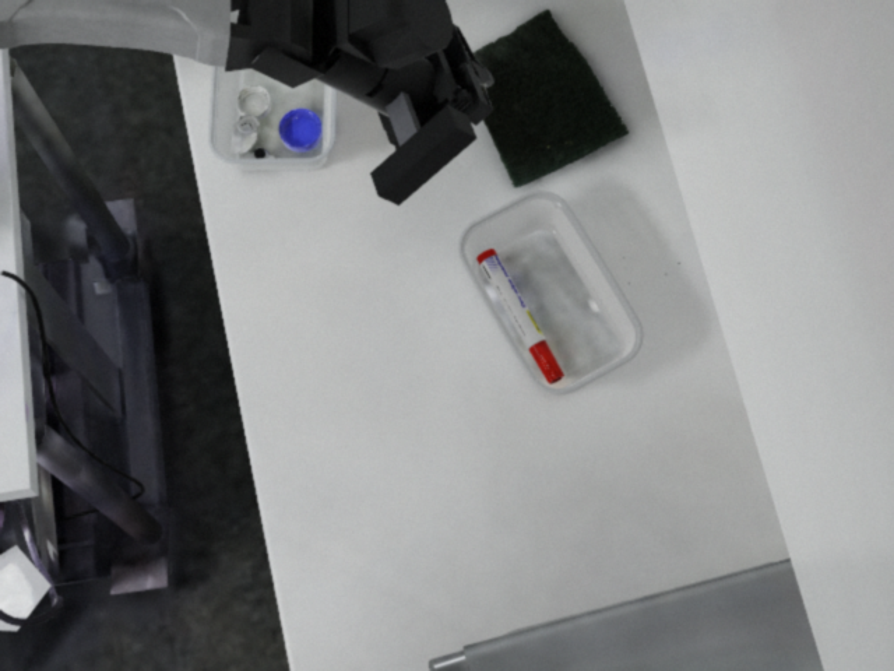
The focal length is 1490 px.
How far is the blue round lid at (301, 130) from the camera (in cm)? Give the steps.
True span ≈ 4.1 cm
Opposite edges: (279, 130), (322, 130)
Span in pixels = 322 − 279 = 43 px
Depth = focal length × true span / span in pixels = 1490 × 4.1 / 43 = 142.1 cm
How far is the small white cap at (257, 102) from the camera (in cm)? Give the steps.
True span ≈ 3.3 cm
Opposite edges: (236, 102), (270, 102)
Span in pixels = 270 − 236 = 34 px
Depth = focal length × true span / span in pixels = 1490 × 3.3 / 34 = 144.6 cm
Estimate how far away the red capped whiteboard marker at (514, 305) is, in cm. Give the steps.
True span ≈ 9.7 cm
Opposite edges: (484, 251), (536, 343)
Span in pixels = √((536 − 484)² + (343 − 251)²) = 106 px
Depth = focal length × true span / span in pixels = 1490 × 9.7 / 106 = 136.3 cm
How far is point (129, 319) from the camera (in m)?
2.216
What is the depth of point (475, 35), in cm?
141.8
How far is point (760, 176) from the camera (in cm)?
53.9
